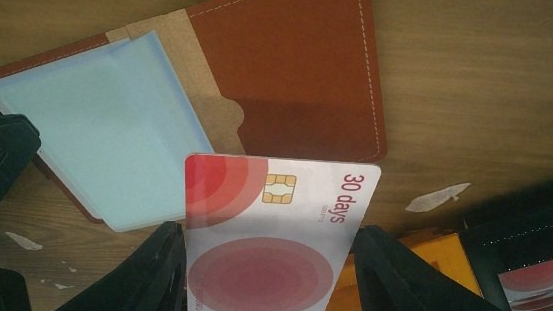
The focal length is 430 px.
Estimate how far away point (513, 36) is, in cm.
18.4
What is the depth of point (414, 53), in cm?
18.7
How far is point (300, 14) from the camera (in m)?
0.167
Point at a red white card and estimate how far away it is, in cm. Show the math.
Location: (256, 261)
Edges: (186, 233), (351, 244)
Apparent size = sqrt((351 - 186)^2 + (244 - 233)^2) = 165 px
Actual size: about 5.4 cm
Depth = focal length * actual size / apparent size = 430 * 5.4 / 165 = 14.1 cm
